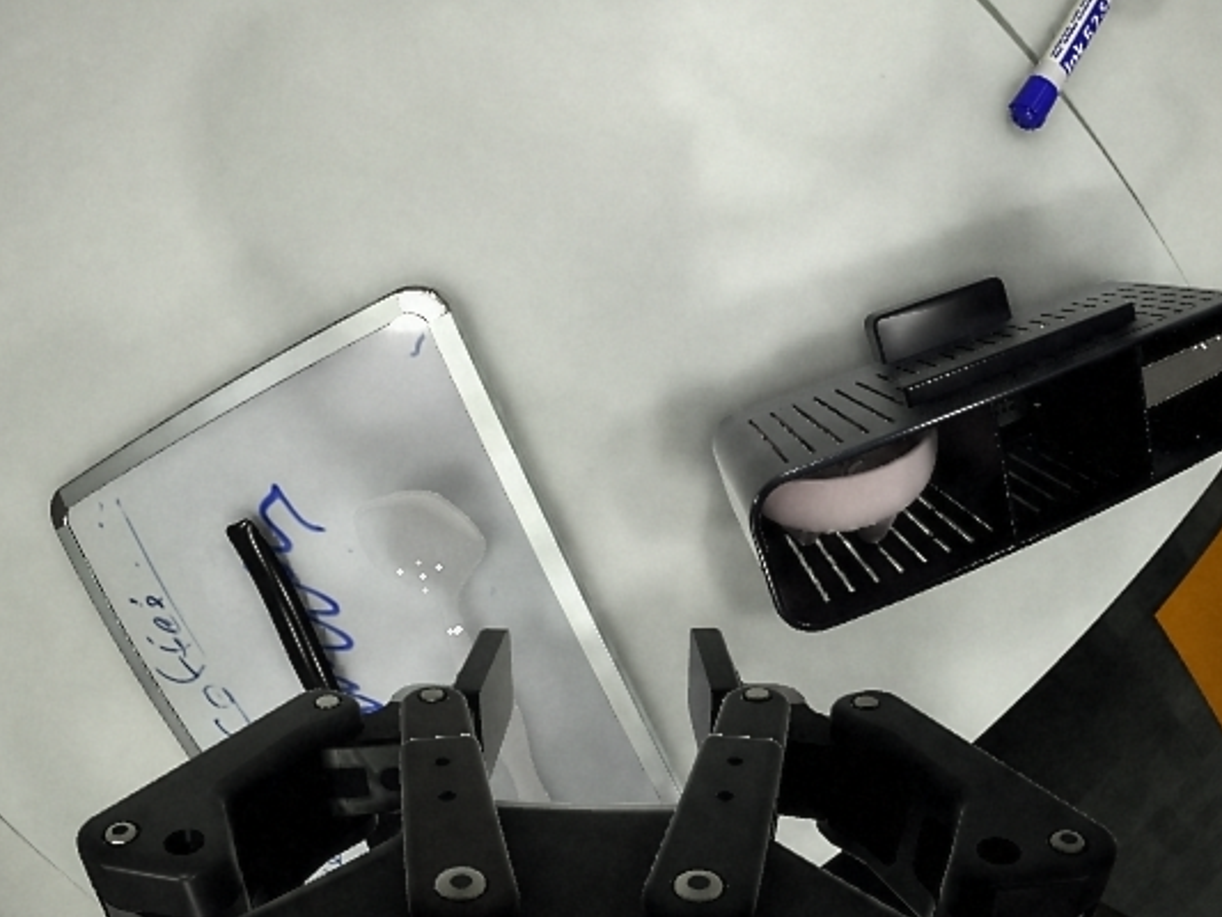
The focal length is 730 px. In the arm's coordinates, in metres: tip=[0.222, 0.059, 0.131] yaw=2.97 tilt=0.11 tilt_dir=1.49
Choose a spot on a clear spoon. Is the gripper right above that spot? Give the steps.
Clear spoon: pixel (432, 528)
Where the gripper would land: (604, 472)
Offset right in the picture ≈ -0.081 m
Offset up in the picture ≈ -0.019 m
Picture right, in the arm's axes = (cos(yaw), sin(yaw)) = (cos(2.97), sin(2.97)) = (-0.985, 0.171)
Picture up, in the arm's axes = (-sin(yaw), cos(yaw)) = (-0.171, -0.985)
Move = offset right × picture right + offset up × picture up = -0.081 × (-0.985, 0.171) + (-0.019) × (-0.171, -0.985) = (0.083, 0.005) m
Target = tip + move = (0.222, 0.059) + (0.083, 0.005) = (0.305, 0.064) m
Length of the move = √(0.083² + 0.005²) = 0.083 m
Lined up (within 0.02 m)? 0.083 ≥ 0.02, so no
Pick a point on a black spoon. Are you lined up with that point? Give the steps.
Black spoon: pixel (264, 558)
Where the gripper would land: (604, 472)
Offset right in the picture ≈ -0.173 m
Offset up in the picture ≈ -0.038 m
Picture right, in the arm's axes = (cos(yaw), sin(yaw)) = (cos(2.97), sin(2.97)) = (-0.985, 0.171)
Picture up, in the arm's axes = (-sin(yaw), cos(yaw)) = (-0.171, -0.985)
Move = offset right × picture right + offset up × picture up = -0.173 × (-0.985, 0.171) + (-0.038) × (-0.171, -0.985) = (0.177, 0.008) m
Target = tip + move = (0.222, 0.059) + (0.177, 0.008) = (0.399, 0.067) m
Length of the move = √(0.177² + 0.008²) = 0.177 m
Lined up (within 0.02 m)? 0.177 ≥ 0.02, so no
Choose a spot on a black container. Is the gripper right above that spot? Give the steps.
Black container: pixel (1085, 439)
Where the gripper would land: (604, 472)
Offset right in the picture ≈ 0.219 m
Offset up in the picture ≈ 0.032 m
Picture right, in the arm's axes = (cos(yaw), sin(yaw)) = (cos(2.97), sin(2.97)) = (-0.985, 0.171)
Picture up, in the arm's axes = (-sin(yaw), cos(yaw)) = (-0.171, -0.985)
Move = offset right × picture right + offset up × picture up = 0.219 × (-0.985, 0.171) + 0.032 × (-0.171, -0.985) = (-0.221, 0.006) m
Target = tip + move = (0.222, 0.059) + (-0.221, 0.006) = (0.001, 0.065) m
Length of the move = √((-0.221)² + 0.006²) = 0.221 m
Lined up (within 0.02 m)? 0.221 ≥ 0.02, so no
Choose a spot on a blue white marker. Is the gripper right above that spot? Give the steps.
Blue white marker: pixel (1087, 5)
Where the gripper would land: (604, 472)
Offset right in the picture ≈ 0.259 m
Offset up in the picture ≈ 0.262 m
Picture right, in the arm's axes = (cos(yaw), sin(yaw)) = (cos(2.97), sin(2.97)) = (-0.985, 0.171)
Picture up, in the arm's axes = (-sin(yaw), cos(yaw)) = (-0.171, -0.985)
Move = offset right × picture right + offset up × picture up = 0.259 × (-0.985, 0.171) + 0.262 × (-0.171, -0.985) = (-0.300, -0.214) m
Target = tip + move = (0.222, 0.059) + (-0.300, -0.214) = (-0.078, -0.155) m
Length of the move = √((-0.300)² + (-0.214)²) = 0.369 m
Lined up (within 0.02 m)? 0.369 ≥ 0.02, so no
